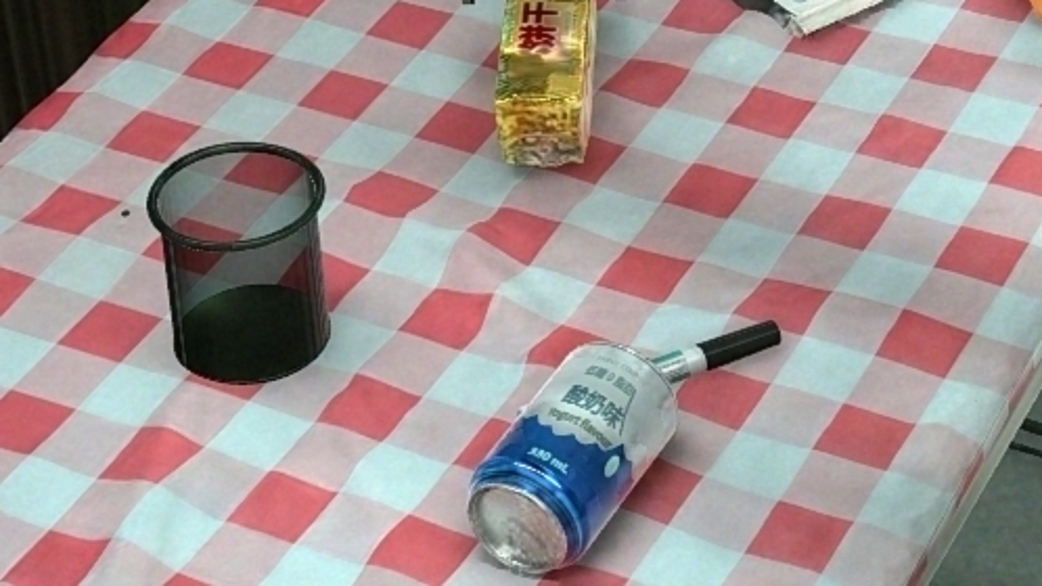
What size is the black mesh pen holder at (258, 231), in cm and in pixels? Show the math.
Real size ~ 12.6 cm
Edge pixels: (234, 142), (242, 384)
Size in pixels = sqrt((242 - 234)**2 + (384 - 142)**2) = 242 px
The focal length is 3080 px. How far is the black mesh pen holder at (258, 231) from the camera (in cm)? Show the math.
Distance = focal length * real size / size in pixels = 3080 * 12.6 / 242 = 160.4 cm
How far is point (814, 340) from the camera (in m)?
1.609
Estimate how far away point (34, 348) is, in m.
1.622
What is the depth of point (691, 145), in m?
1.760
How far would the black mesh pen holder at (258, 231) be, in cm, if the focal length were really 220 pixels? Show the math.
Distance = focal length * real size / size in pixels = 220 * 12.6 / 242 = 11.5 cm
